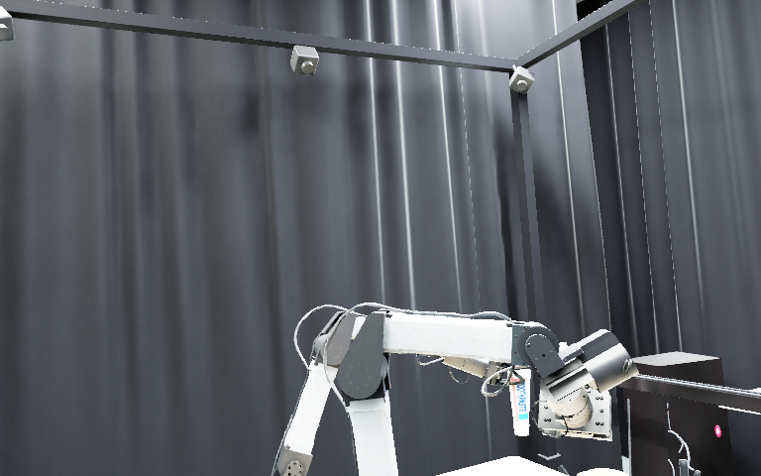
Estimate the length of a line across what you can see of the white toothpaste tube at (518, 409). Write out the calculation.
True span ≈ 15.5 cm
Edges: (518, 435), (520, 370)
Span in the image = √((520 − 518)² + (435 − 370)²) = 65 px
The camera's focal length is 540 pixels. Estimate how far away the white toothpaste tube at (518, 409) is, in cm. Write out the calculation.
Distance = focal length × true span ÷ span in the image = 540 × 15.5 ÷ 65 = 128.8 cm
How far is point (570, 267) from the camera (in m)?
2.48
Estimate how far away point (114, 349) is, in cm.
201.8
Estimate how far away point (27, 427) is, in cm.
181.4
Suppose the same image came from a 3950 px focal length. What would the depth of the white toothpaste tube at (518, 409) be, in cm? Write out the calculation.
Distance = focal length × true span ÷ span in the image = 3950 × 15.5 ÷ 65 = 941.9 cm
